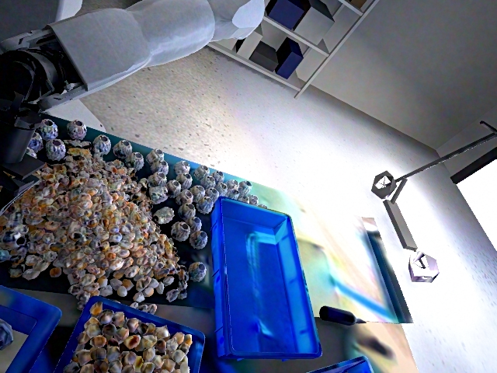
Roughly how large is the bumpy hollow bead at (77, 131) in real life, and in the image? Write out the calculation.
Physical span ≈ 4.6 cm
Opposite edges: (72, 121), (81, 139)
Apparent span = √((81 - 72)² + (139 - 121)²) = 20 px
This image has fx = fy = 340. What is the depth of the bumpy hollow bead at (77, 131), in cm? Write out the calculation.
Depth = focal length × physical span / apparent span = 340 × 4.6 / 20 = 78.2 cm
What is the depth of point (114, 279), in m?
0.639
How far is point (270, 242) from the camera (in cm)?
93.1
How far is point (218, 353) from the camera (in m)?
0.671
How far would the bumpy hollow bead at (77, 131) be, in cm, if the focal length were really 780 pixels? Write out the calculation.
Depth = focal length × physical span / apparent span = 780 × 4.6 / 20 = 179.4 cm
